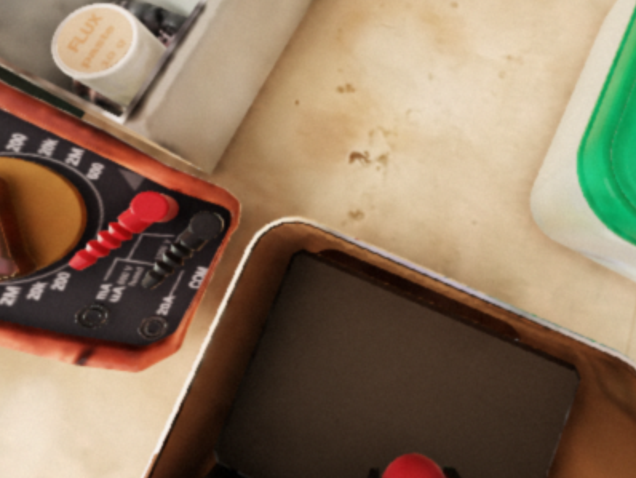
How far does the green lidded tub at 588,239 sit from pixel 259,397? Measure in millimeters. Leave out the unit.
145
Is the green lidded tub at 588,239 at a shallower depth than pixel 42,59? (yes/no)
Yes.
Range to the black banana plug at 195,235? Measure in millimeters. Leave out the unit.
125
whats closer to the camera pixel 304,103 or pixel 272,269
pixel 272,269
Tell me whether pixel 259,397 is closer to the camera than pixel 7,8. (yes/no)
Yes.
How much distance separates the camera from pixel 449,411? Measure in millimeters. Leave out the unit.
104
the depth at pixel 18,224? Measure in millimeters. Leave out the unit.
126
